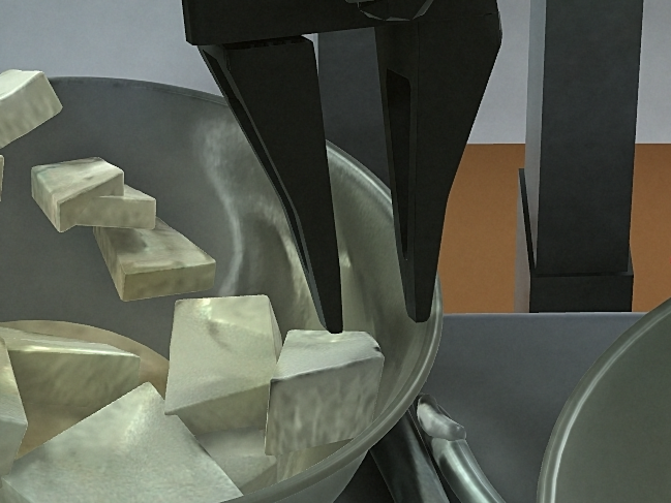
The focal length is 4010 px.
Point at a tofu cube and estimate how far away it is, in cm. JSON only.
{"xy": [307, 390], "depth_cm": 97.2}
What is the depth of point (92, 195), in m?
1.005
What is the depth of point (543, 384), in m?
1.063
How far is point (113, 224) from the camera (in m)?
1.009
